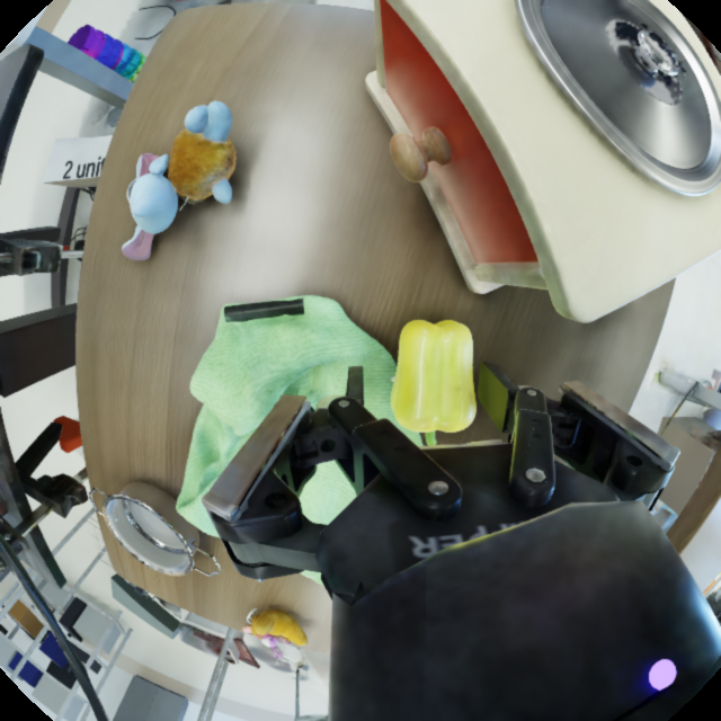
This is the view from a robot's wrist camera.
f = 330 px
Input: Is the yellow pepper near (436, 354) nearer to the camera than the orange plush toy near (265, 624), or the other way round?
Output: The yellow pepper is closer to the camera.
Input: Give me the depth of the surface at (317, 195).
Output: Looks like 16.9 cm.
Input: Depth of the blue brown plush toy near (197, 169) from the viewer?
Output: It's 13.5 cm away.
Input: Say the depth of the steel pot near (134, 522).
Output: Somewhere near 24.6 cm.
